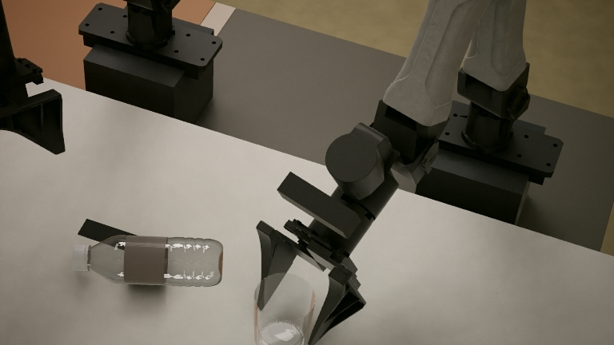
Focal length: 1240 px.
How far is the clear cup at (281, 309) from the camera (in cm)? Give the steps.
Physical span ≈ 6.6 cm
Edge pixels: (254, 309), (314, 309)
Span in pixels = 314 − 254 = 60 px
Distance = focal length × physical span ÷ span in pixels = 1240 × 6.6 ÷ 60 = 136.4 cm
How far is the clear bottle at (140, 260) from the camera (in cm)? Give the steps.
Physical span ≈ 16.2 cm
Edge pixels: (84, 258), (222, 263)
Span in pixels = √((222 − 84)² + (263 − 258)²) = 138 px
Distance = focal length × physical span ÷ span in pixels = 1240 × 16.2 ÷ 138 = 145.6 cm
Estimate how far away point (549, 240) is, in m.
1.566
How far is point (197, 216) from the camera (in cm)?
155.5
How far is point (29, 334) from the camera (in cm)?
141.3
